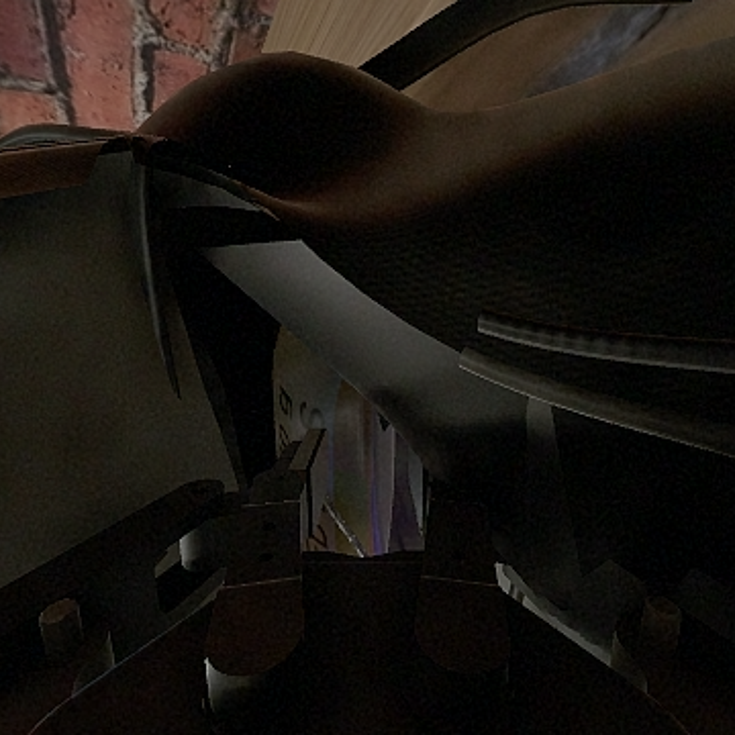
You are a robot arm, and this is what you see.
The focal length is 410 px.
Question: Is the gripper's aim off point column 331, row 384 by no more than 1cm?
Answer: No

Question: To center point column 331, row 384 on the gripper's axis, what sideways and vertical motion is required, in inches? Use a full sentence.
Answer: To center point column 331, row 384 on the tool axis, the gripper moves 0.6in left and 0.8in up.

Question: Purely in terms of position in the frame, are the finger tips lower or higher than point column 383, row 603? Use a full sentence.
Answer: The finger tips are higher in the frame.

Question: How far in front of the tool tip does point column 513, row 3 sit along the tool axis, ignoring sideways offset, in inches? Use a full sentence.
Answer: The gripper's remaining advance to be level with point column 513, row 3 is 0.3in.

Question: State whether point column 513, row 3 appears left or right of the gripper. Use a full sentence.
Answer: From the hand's current position, point column 513, row 3 is to the right.

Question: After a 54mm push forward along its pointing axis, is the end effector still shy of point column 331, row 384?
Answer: No

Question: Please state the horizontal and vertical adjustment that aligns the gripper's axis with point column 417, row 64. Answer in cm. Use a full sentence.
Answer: To center point column 417, row 64 on the tool axis, the gripper moves 1.8cm right and 14.0cm up.

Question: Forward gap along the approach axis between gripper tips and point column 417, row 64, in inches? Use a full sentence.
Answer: In the gripper's forward direction, the gap from the tips to point column 417, row 64 measures 1.2in.

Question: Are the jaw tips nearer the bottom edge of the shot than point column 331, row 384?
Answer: Yes.

